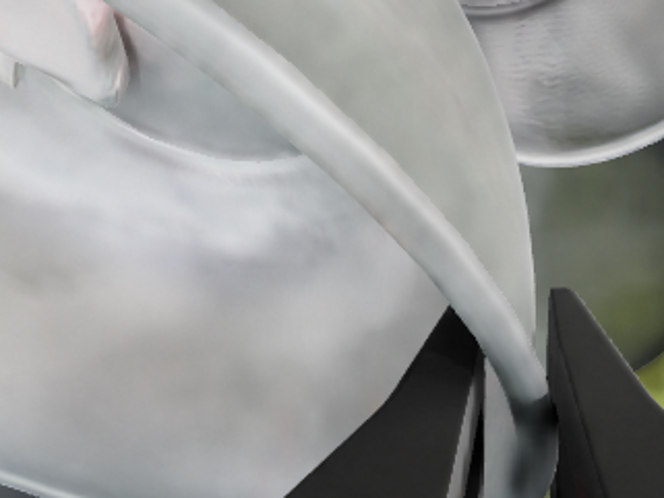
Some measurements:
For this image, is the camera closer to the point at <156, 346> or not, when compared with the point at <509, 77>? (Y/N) Y
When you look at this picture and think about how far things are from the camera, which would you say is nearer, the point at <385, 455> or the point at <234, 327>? point at <385, 455>
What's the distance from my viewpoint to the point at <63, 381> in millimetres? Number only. 194
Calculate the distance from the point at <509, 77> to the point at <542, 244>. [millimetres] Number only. 132
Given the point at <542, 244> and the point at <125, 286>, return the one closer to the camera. point at <125, 286>
